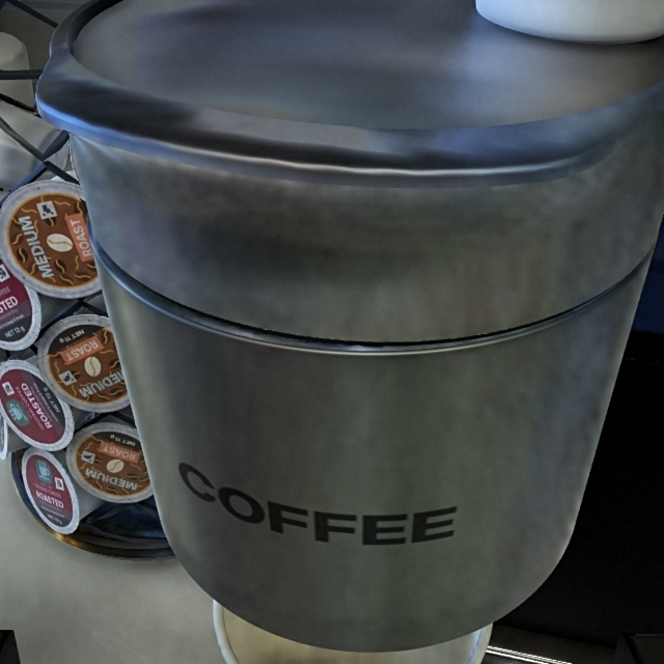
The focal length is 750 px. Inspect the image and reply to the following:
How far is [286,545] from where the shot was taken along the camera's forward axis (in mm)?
153

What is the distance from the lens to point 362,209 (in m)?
0.10

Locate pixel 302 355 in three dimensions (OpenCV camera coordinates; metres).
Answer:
(-0.005, 0.004, 0.120)

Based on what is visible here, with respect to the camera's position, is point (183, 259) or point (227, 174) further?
point (183, 259)

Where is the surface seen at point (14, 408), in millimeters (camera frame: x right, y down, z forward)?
(-159, 38, 376)

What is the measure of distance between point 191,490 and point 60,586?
310mm

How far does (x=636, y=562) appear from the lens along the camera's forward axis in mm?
308

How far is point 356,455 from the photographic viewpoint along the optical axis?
133mm

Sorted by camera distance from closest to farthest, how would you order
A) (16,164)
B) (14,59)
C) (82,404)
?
1. (82,404)
2. (16,164)
3. (14,59)

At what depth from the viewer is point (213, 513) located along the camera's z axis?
158mm

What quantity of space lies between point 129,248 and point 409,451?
60 millimetres

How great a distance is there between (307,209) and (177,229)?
2.4cm

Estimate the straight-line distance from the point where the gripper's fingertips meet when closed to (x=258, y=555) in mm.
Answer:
40

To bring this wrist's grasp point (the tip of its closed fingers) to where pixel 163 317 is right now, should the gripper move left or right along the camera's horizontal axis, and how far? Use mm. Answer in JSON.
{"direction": "left", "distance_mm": 28}

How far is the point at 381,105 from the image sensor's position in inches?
4.19

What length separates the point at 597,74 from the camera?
117 millimetres

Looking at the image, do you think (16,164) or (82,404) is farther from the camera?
(16,164)

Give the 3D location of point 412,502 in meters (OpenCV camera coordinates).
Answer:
(0.015, 0.032, 0.141)

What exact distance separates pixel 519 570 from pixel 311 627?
0.05 meters

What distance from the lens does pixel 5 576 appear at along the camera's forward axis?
0.43 m

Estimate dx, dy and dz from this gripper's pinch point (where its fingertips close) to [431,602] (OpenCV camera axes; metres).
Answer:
(0.023, 0.012, 0.041)

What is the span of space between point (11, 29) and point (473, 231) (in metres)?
0.63

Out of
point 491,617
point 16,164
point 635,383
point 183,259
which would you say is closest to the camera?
point 183,259

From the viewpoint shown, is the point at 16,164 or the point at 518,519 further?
the point at 16,164

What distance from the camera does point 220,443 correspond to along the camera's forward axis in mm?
142

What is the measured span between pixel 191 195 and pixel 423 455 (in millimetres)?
61

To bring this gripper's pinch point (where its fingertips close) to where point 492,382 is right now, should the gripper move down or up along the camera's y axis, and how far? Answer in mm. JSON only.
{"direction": "up", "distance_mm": 38}
